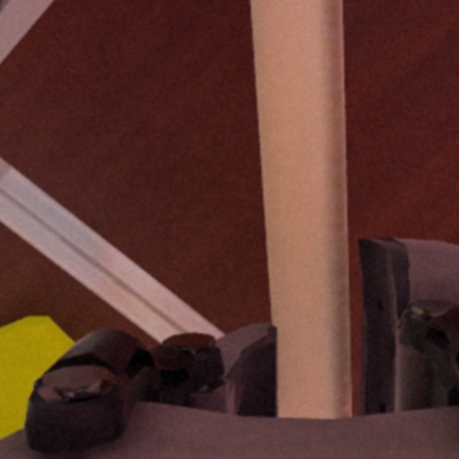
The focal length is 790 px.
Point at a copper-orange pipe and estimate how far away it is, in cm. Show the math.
Pixel: (299, 213)
Edge pixels: (260, 133), (345, 131)
Apparent size = sqrt((345 - 260)**2 + (133 - 131)**2) = 85 px
Real size ~ 1.5 cm
Depth = focal length * real size / apparent size = 790 * 1.5 / 85 = 13.9 cm
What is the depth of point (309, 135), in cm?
13.3
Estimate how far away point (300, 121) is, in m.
0.132
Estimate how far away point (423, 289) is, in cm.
11.9
